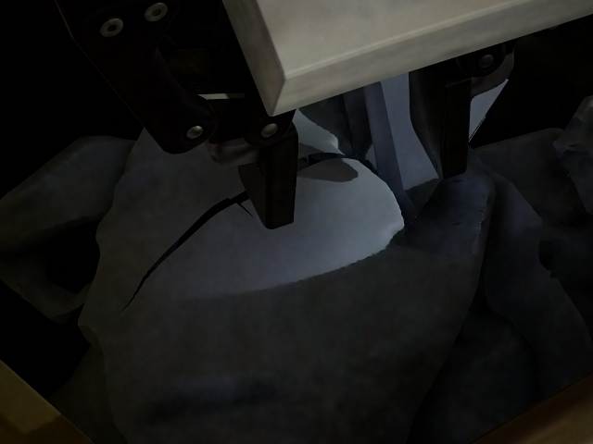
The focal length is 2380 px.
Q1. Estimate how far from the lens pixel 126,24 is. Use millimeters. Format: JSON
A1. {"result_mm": 489}

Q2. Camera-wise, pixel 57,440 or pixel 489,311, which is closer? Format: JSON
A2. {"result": "pixel 57,440"}

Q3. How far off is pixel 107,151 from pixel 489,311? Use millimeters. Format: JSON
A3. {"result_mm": 120}

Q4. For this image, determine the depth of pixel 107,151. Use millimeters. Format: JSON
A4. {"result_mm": 674}

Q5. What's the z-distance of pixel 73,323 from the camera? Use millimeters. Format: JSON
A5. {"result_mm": 670}

